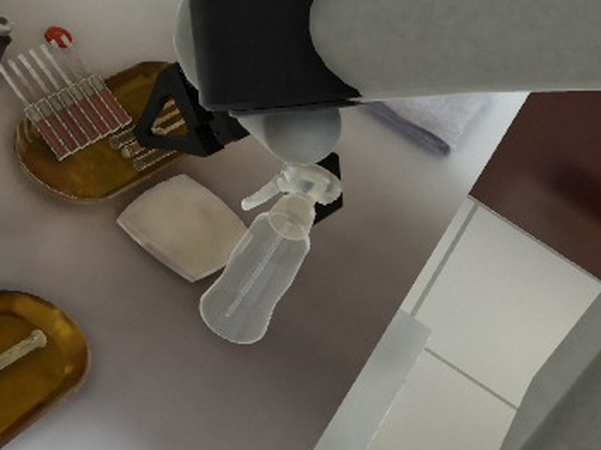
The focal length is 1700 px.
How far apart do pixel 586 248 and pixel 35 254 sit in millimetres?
1881

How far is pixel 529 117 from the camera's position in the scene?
2801 mm

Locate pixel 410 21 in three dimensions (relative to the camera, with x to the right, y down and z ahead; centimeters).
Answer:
(4.4, -8.2, 68.1)

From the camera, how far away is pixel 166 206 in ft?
3.927

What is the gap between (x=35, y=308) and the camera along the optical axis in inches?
42.52

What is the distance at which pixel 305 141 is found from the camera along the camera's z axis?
735 millimetres

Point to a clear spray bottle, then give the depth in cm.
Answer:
(240, 291), 111.8 cm

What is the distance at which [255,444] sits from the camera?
1091 mm

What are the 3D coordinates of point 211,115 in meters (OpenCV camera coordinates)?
(-0.061, -0.075, 1.160)

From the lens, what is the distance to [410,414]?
2.474 metres

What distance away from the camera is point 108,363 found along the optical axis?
3.558ft

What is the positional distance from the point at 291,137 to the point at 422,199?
625 millimetres

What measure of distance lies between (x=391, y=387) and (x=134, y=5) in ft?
1.950

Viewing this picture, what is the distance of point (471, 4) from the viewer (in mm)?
669
